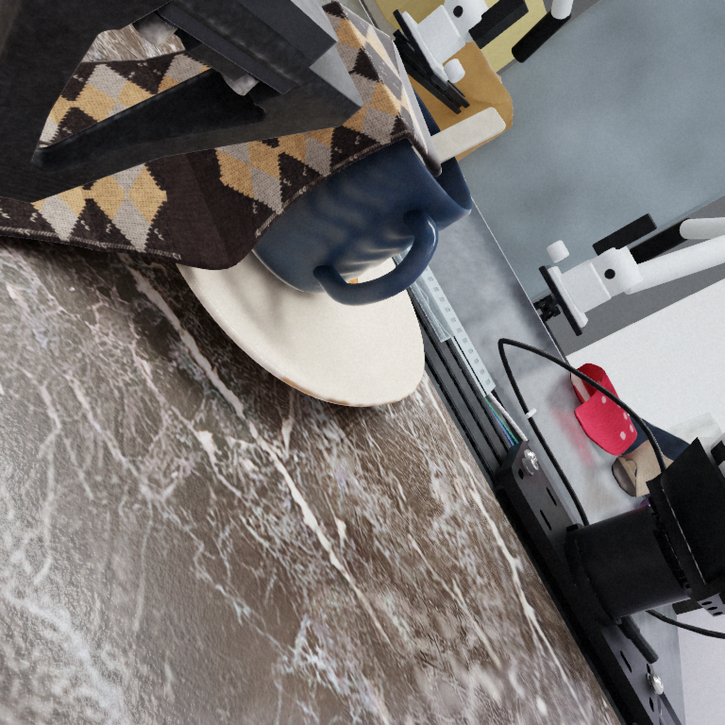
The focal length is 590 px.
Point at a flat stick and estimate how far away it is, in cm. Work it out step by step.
Pixel: (480, 123)
Edges: (461, 120), (474, 146)
Span in the image = sqrt((474 - 461)^2 + (146 - 120)^2) = 29 px
Physical span: about 1.5 cm
Distance = focal length * physical span / span in the image = 590 * 1.5 / 29 = 30.5 cm
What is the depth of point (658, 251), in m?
1.014
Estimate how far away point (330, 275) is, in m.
0.263
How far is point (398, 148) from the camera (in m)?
0.227
